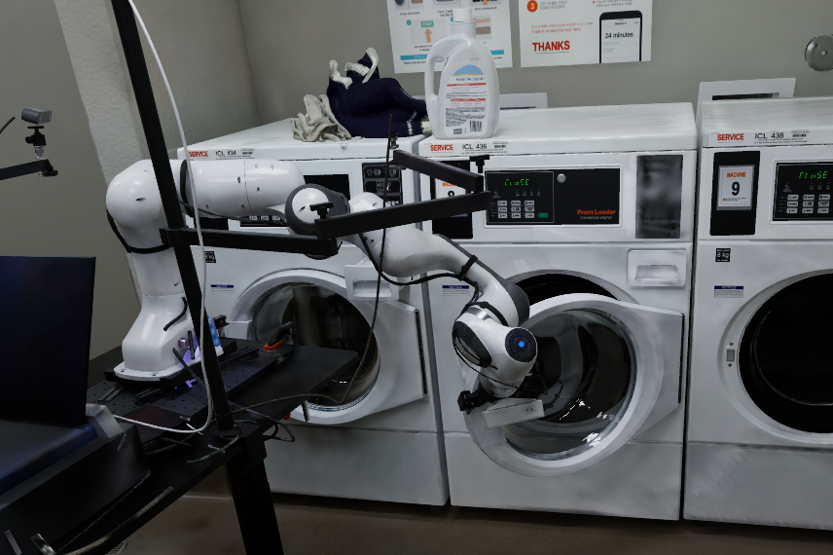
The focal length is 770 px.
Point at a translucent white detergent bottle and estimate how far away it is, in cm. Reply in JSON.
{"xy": [468, 81], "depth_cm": 189.9}
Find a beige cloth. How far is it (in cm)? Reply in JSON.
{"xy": [327, 129], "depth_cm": 210.8}
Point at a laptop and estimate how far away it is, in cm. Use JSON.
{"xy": [20, 343], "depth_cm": 122.4}
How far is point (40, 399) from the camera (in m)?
1.215
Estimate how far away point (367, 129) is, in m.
2.065
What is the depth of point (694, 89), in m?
2.504
